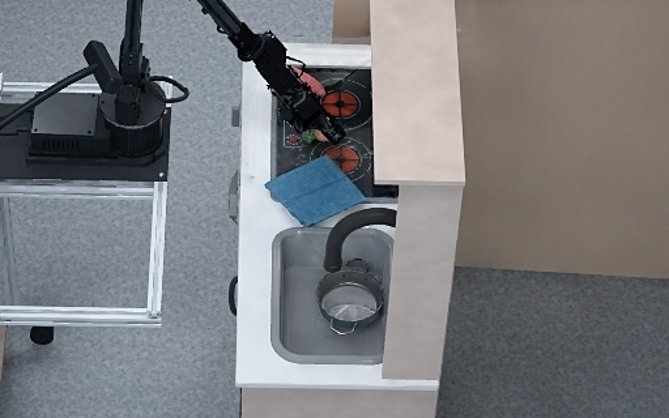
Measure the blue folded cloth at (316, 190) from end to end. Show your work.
Physical size: about 10.9 cm
Edges: (284, 206), (347, 176)
Apparent size = sqrt((347 - 284)^2 + (206 - 176)^2) = 70 px
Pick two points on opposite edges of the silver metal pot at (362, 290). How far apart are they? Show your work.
Physical size: about 10.1 cm
Edges: (322, 314), (378, 279)
Apparent size = sqrt((378 - 322)^2 + (314 - 279)^2) = 66 px
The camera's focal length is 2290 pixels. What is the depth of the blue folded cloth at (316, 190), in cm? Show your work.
Depth = focal length * physical size / apparent size = 2290 * 10.9 / 70 = 356.6 cm
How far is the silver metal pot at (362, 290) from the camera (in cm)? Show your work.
Depth = focal length * physical size / apparent size = 2290 * 10.1 / 66 = 350.4 cm
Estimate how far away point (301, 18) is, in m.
4.58
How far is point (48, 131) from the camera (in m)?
3.38
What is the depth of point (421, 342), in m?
3.11
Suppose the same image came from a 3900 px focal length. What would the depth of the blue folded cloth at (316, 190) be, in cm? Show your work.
Depth = focal length * physical size / apparent size = 3900 * 10.9 / 70 = 607.3 cm
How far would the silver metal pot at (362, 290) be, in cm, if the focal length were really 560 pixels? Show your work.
Depth = focal length * physical size / apparent size = 560 * 10.1 / 66 = 85.7 cm
